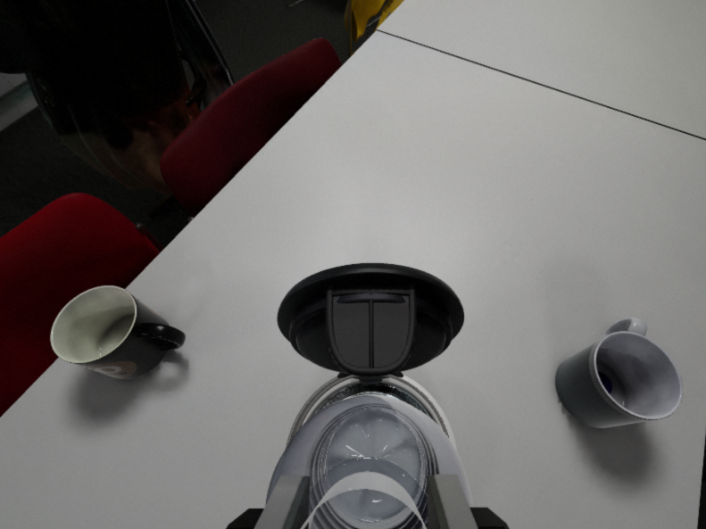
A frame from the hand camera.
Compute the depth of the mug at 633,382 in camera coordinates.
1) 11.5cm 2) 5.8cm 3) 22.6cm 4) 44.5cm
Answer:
4
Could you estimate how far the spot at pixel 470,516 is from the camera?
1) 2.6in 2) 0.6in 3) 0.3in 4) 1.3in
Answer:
1
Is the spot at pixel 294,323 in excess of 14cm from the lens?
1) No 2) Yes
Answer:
2
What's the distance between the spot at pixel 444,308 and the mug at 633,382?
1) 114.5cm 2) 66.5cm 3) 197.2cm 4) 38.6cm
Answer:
4
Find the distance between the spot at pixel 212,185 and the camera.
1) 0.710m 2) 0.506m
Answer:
1
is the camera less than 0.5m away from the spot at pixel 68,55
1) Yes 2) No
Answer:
2
